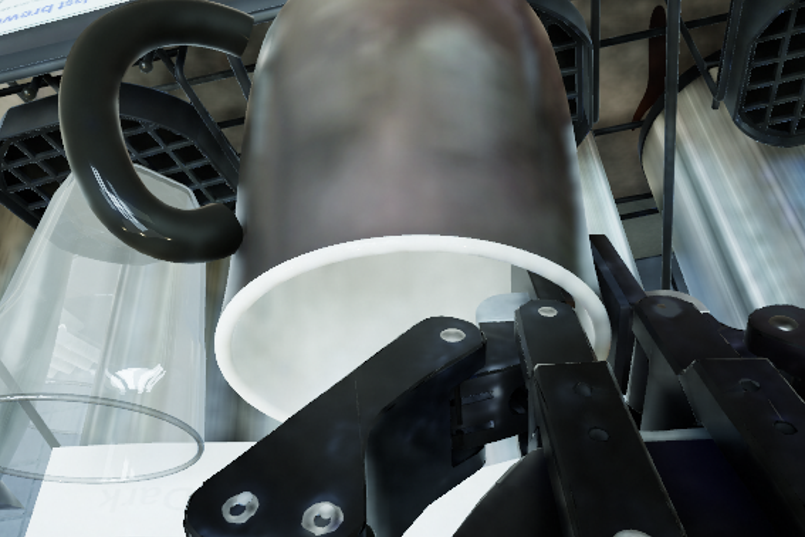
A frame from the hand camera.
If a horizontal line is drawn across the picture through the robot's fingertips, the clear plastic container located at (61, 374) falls below it.
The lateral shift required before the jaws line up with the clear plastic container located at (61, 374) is 15cm to the left.
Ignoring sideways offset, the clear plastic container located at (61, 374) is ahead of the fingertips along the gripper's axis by 4cm.
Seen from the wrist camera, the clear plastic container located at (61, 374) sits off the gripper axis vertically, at 6cm down.
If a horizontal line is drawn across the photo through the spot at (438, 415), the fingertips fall above it.
